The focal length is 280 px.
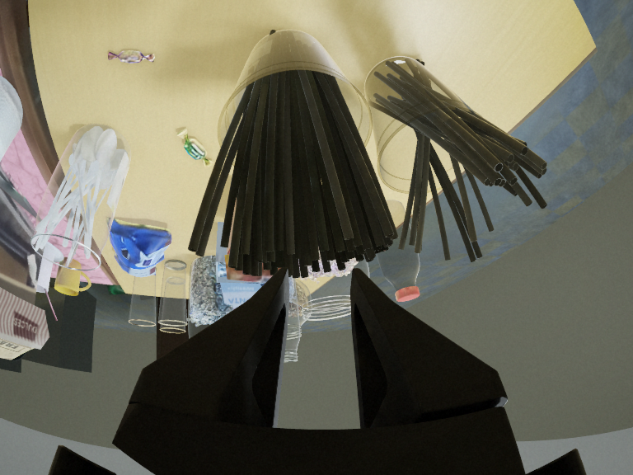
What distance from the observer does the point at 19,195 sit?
0.287 metres

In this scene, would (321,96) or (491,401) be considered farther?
(321,96)

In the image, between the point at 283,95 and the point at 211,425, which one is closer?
the point at 211,425

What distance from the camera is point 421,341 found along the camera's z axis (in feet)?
0.185

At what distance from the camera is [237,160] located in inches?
7.77

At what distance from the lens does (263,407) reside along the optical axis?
0.083 meters

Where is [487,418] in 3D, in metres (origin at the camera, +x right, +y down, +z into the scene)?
(0.029, 0.030, 0.034)

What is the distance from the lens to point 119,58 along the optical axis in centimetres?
18.5

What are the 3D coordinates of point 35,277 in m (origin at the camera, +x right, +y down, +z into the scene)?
(-0.486, 0.069, 0.304)

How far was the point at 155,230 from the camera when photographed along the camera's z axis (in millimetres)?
438

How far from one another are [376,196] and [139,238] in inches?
17.04

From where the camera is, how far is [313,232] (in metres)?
0.202

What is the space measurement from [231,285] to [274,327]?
45.1 centimetres

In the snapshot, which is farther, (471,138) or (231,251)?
(231,251)

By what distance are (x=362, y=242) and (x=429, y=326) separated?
12.9cm

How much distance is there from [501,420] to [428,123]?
23.3 cm

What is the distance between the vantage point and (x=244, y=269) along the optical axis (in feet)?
0.616
